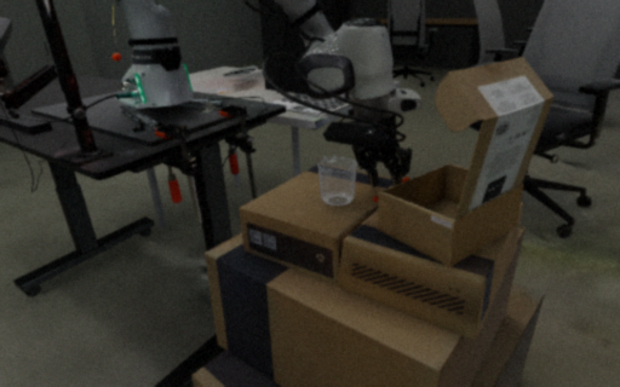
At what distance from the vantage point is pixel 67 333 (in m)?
1.52

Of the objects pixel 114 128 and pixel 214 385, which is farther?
pixel 114 128

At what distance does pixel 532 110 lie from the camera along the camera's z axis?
59.4cm

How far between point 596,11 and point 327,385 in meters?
2.12

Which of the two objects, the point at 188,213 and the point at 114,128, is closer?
the point at 114,128

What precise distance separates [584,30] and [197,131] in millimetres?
1959

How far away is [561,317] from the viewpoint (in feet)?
4.97

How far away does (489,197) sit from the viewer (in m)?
0.65

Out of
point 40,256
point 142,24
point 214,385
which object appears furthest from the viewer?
point 40,256

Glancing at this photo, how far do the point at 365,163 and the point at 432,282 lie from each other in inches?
13.16

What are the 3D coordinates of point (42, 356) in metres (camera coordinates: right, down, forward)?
(-0.936, 0.571, 1.428)

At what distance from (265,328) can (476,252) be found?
0.45 metres

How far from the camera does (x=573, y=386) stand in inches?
49.34

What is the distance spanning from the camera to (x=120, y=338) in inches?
58.76

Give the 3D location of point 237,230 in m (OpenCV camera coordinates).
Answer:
(-0.381, 0.195, 2.152)

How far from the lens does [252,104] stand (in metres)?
1.28

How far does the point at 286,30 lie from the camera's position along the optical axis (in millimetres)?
1543
